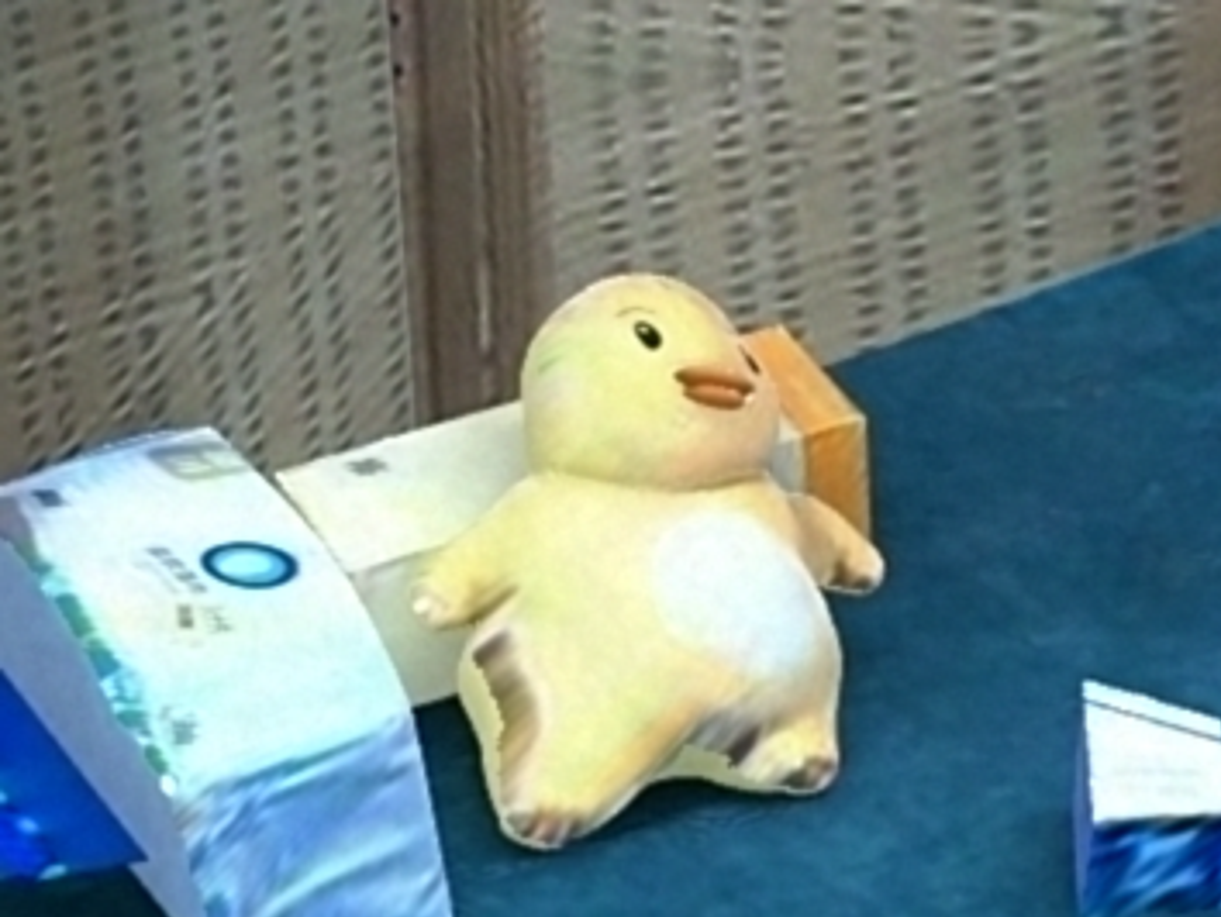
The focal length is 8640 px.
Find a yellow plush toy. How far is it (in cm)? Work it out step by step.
Pixel: (653, 518)
Edge pixels: (538, 335), (731, 785)
Size in pixels = √((731 − 538)² + (785 − 335)²) = 490 px
True size ≈ 18.1 cm
Depth = focal length × true size / size in pixels = 8640 × 18.1 / 490 = 319.2 cm
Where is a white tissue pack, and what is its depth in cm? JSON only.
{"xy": [143, 742], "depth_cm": 307.4}
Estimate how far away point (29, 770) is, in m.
3.13
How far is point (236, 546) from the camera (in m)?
3.15
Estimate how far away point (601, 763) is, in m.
3.15
